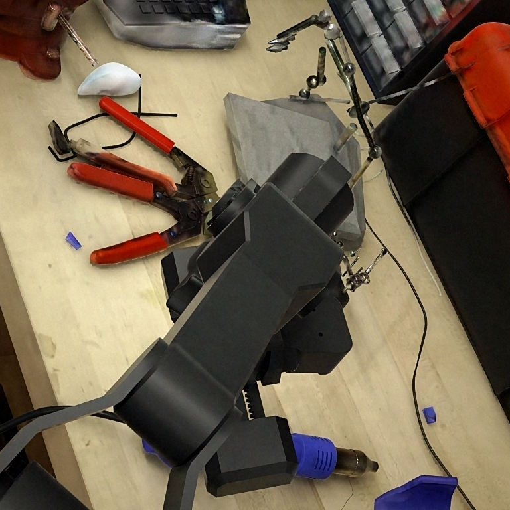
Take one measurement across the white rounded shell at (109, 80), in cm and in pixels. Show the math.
Real span ≈ 3.3 cm
Edge pixels: (109, 63), (109, 95)
Span in pixels = 95 − 63 = 32 px
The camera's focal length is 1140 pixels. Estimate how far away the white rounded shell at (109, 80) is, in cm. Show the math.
Depth = focal length × real span / span in pixels = 1140 × 3.3 / 32 = 117.6 cm
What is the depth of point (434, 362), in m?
1.224
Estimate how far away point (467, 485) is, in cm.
114.8
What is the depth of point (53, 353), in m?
0.948
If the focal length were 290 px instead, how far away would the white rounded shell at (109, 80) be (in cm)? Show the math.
Depth = focal length × real span / span in pixels = 290 × 3.3 / 32 = 29.9 cm
